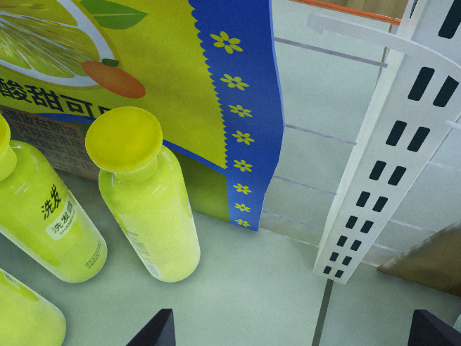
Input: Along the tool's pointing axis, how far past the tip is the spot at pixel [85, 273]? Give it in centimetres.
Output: approximately 21.0cm
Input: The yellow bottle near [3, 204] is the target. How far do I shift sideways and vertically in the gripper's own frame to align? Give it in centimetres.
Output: 15.3cm left and 3.8cm down
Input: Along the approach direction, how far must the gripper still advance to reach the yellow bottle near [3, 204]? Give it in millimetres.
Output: approximately 133mm
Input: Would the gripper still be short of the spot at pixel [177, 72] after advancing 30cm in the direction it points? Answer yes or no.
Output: no
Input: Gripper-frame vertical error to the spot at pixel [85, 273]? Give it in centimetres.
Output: 14.8cm down
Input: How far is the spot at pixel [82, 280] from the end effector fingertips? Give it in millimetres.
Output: approximately 307mm
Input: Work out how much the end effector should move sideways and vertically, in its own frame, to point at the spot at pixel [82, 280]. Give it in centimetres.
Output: 15.3cm left and 15.7cm down
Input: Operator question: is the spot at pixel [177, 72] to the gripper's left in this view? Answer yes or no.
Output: yes
